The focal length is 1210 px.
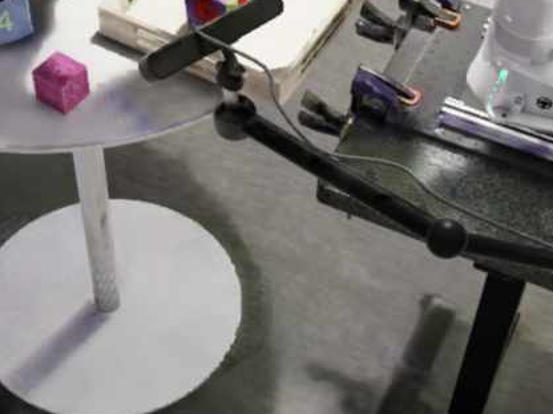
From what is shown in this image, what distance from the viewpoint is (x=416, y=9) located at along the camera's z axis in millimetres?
1938

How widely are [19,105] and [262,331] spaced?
117.2cm

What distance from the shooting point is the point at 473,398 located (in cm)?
248.5

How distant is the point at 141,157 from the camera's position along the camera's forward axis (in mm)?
3077

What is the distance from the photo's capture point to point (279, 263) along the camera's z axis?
2.88m

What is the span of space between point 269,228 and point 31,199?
581mm

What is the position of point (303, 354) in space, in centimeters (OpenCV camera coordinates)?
(6.1, 33.4, 272.5)

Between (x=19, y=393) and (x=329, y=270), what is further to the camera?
(x=329, y=270)

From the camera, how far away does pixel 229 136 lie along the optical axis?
1.35 m

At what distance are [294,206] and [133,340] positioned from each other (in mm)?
545

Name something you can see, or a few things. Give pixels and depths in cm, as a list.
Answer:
- pink block (67, 86): 168.3 cm

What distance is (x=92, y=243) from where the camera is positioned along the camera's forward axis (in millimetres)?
2561

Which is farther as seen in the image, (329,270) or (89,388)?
(329,270)

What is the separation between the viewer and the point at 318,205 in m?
3.00

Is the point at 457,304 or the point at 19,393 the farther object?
the point at 457,304

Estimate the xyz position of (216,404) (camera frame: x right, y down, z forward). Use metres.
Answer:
(-0.131, 0.429, 2.639)

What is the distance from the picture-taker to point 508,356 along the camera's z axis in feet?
8.99

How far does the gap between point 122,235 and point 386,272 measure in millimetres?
631
